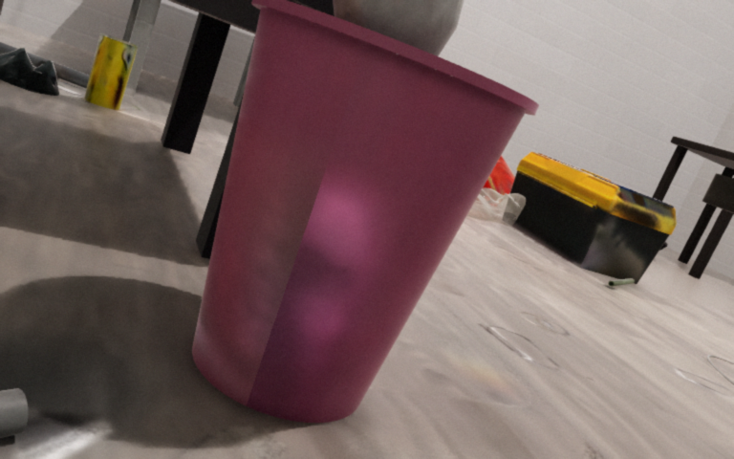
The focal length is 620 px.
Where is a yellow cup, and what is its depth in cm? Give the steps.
Position in the image: (107, 52)
Edges: (99, 105), (119, 39)
Span in pixels = √((119 - 99)² + (105 - 39)²) = 69 px
True span ≈ 12.4 cm
Distance from the camera = focal length · true span / span in pixels = 620 · 12.4 / 69 = 111.4 cm
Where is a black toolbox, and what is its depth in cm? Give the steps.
Position in the image: (570, 215)
Edges: (511, 188), (659, 250)
Span in pixels = √((659 - 511)² + (250 - 188)²) = 160 px
True span ≈ 38.8 cm
Distance from the camera = focal length · true span / span in pixels = 620 · 38.8 / 160 = 150.3 cm
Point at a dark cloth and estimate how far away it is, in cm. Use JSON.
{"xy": [12, 61], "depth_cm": 104.0}
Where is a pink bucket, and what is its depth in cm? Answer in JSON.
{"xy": [404, 154], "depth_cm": 33.5}
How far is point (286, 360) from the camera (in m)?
0.378
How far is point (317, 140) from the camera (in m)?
0.336
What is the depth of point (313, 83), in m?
0.331
